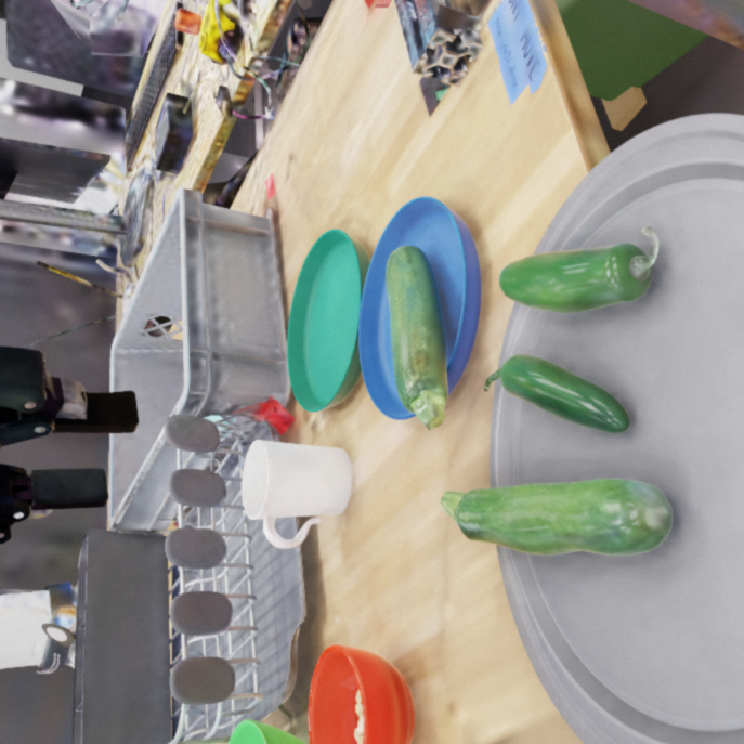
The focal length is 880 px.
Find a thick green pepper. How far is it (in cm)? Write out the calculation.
Pixel: (612, 271)
Endpoints: (575, 249), (590, 310)
Size in the image = sqrt((590 - 575)**2 + (310 - 249)**2) = 63 px
True size ~ 3.8 cm
Distance = focal length * true size / size in the image = 880 * 3.8 / 63 = 53.1 cm
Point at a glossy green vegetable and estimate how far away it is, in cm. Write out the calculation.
Pixel: (592, 413)
Endpoints: (553, 414), (569, 370)
Size in the image = sqrt((569 - 553)**2 + (414 - 370)**2) = 47 px
True size ~ 2.9 cm
Distance = focal length * true size / size in the image = 880 * 2.9 / 47 = 54.3 cm
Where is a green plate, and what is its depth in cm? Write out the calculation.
Pixel: (334, 309)
Endpoints: (320, 410), (334, 229)
Size in the image = sqrt((334 - 320)**2 + (410 - 229)**2) = 182 px
True size ~ 18.5 cm
Distance = focal length * true size / size in the image = 880 * 18.5 / 182 = 89.5 cm
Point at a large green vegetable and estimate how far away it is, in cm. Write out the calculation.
Pixel: (566, 516)
Endpoints: (556, 483), (556, 554)
Size in the image = 554 - 483 = 71 px
True size ~ 4.1 cm
Distance = focal length * true size / size in the image = 880 * 4.1 / 71 = 50.8 cm
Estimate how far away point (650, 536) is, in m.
0.449
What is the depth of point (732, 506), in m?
0.440
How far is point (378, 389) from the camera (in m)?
0.767
